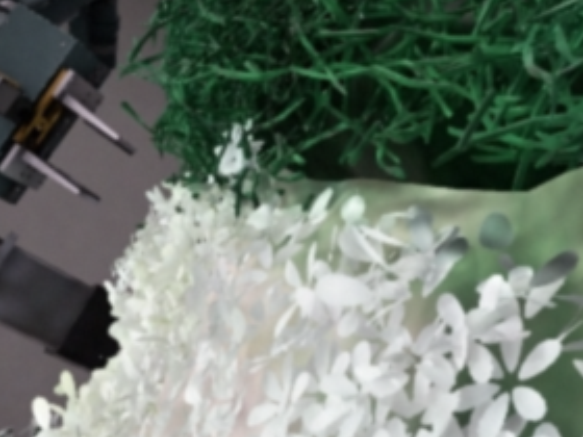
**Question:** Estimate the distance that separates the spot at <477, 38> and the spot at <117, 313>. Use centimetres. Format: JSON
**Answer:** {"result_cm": 34.2}

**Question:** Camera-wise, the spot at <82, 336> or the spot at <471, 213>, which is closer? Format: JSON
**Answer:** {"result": "spot at <471, 213>"}

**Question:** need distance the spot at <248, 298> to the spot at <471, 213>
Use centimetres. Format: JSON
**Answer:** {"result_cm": 8.8}

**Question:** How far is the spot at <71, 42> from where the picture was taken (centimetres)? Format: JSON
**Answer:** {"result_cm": 54.2}

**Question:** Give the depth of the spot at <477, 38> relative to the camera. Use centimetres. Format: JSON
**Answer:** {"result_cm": 19.9}

